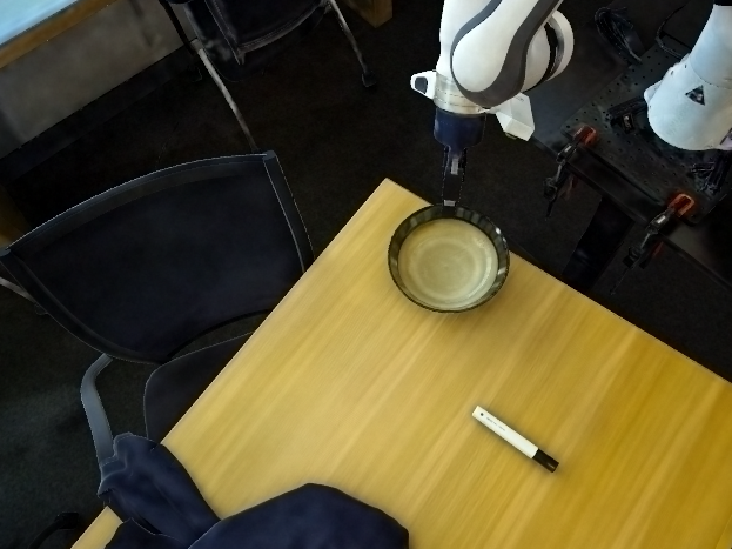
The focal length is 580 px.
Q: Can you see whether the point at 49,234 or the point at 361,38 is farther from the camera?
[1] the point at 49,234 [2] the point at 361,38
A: [2] the point at 361,38
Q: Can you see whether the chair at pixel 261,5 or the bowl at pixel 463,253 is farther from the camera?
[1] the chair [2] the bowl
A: [1] the chair
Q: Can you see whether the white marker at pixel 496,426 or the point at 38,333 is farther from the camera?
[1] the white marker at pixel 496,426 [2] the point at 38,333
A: [2] the point at 38,333
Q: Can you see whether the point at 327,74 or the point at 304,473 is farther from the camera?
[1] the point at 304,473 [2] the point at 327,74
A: [2] the point at 327,74
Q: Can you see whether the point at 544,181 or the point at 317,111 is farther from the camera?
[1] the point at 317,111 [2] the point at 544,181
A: [1] the point at 317,111
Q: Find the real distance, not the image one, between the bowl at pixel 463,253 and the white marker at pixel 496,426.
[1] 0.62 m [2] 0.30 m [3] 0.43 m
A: [2] 0.30 m
